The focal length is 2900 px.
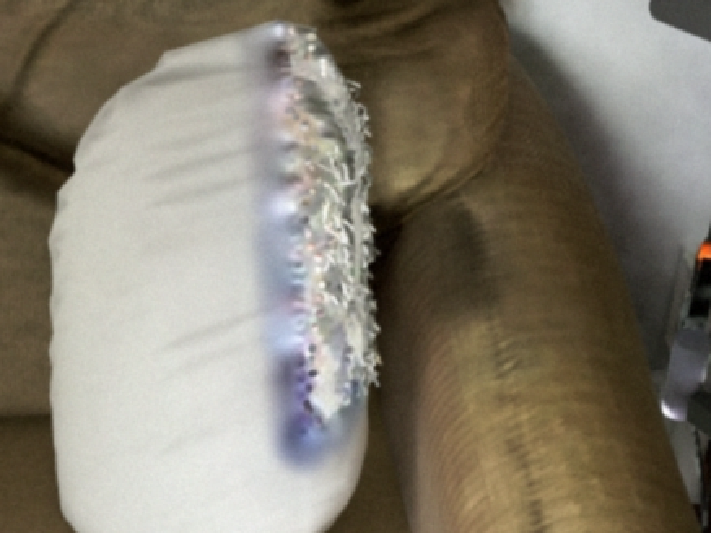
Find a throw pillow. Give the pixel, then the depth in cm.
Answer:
[205, 268], 248.4 cm

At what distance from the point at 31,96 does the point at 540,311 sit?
1.647 feet

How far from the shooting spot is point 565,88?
300.3 centimetres

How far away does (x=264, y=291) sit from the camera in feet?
8.10

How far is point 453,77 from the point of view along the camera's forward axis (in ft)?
8.63

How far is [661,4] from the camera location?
216.8 centimetres

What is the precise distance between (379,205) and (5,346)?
36.1 centimetres

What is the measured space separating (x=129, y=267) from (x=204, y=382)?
121mm

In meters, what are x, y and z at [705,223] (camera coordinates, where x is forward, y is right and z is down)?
(3.136, 0.379, -0.047)

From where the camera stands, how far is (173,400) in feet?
8.16

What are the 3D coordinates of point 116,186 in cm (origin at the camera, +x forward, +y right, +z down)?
(250.4, -20.6, -6.9)

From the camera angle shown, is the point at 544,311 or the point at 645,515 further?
the point at 544,311

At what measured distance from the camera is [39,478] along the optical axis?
8.607 feet

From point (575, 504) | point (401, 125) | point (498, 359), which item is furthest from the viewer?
point (401, 125)

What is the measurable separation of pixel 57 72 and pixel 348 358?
392 millimetres

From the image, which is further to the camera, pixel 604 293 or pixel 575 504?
pixel 604 293

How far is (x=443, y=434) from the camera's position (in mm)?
2446

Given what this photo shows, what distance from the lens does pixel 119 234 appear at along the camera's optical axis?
2502mm
